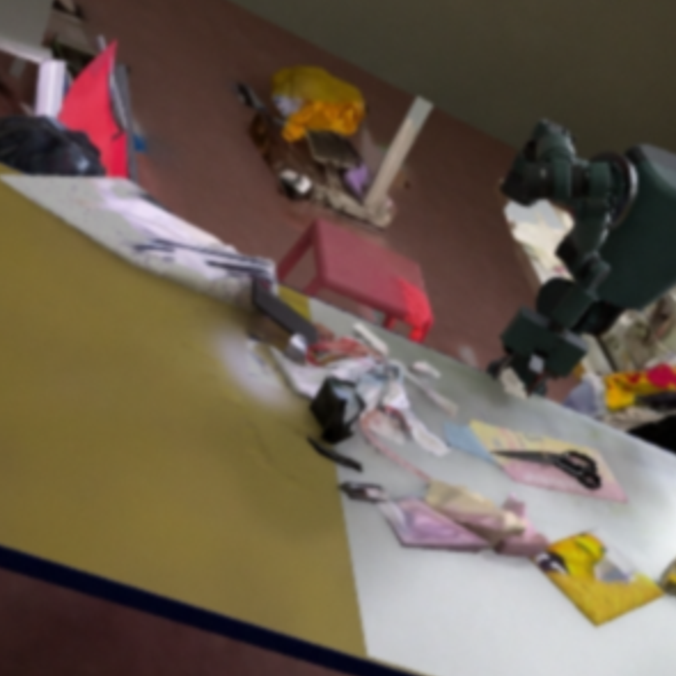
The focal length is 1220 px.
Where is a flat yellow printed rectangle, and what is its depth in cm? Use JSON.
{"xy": [622, 587], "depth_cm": 213.0}
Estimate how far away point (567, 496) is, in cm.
229.9
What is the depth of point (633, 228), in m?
2.47
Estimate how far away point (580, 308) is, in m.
2.31
